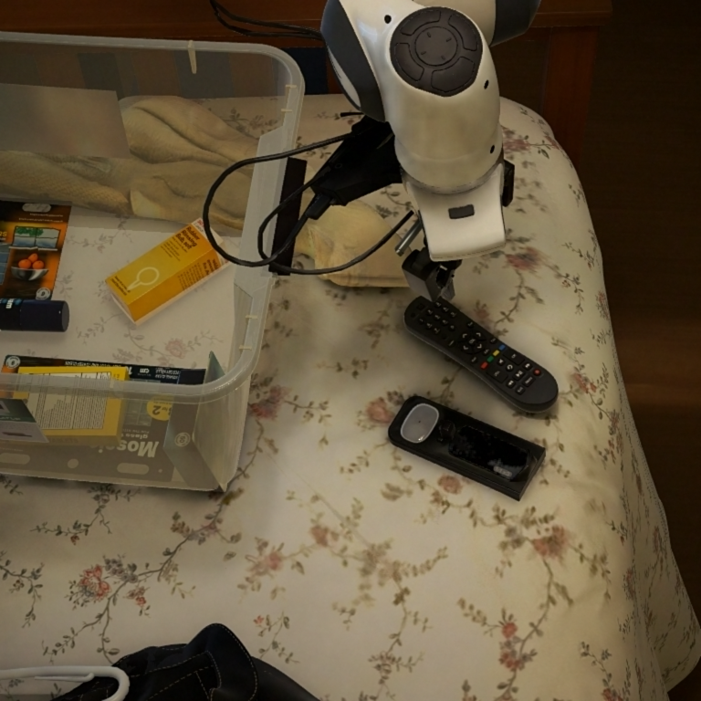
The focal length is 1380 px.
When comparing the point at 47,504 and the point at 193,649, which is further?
the point at 47,504

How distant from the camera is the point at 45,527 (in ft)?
4.45

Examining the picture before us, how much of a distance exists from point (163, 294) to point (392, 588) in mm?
416

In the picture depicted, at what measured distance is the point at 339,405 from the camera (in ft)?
4.63

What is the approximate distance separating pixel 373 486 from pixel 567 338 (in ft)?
0.89

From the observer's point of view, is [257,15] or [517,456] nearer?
[517,456]

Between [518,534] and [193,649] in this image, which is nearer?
[193,649]

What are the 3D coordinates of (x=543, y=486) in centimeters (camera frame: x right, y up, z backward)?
(18.6, -13.2, -133.6)

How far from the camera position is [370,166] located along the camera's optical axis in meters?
1.18

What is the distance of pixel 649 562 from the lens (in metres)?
1.64

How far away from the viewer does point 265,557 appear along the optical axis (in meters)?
1.32

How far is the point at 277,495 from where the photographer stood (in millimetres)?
1359

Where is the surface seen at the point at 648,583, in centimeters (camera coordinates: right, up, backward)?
(35.5, -27.8, -165.1)

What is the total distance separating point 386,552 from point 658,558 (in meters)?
0.52

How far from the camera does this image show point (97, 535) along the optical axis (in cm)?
134.7

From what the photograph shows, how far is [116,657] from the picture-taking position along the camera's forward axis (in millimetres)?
1274

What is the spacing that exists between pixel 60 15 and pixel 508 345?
2.095 ft
